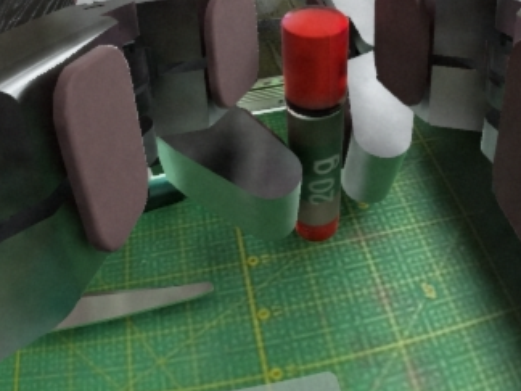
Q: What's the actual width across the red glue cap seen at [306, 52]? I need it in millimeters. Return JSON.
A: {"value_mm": 19}
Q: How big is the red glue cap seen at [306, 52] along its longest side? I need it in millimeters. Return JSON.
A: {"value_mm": 34}
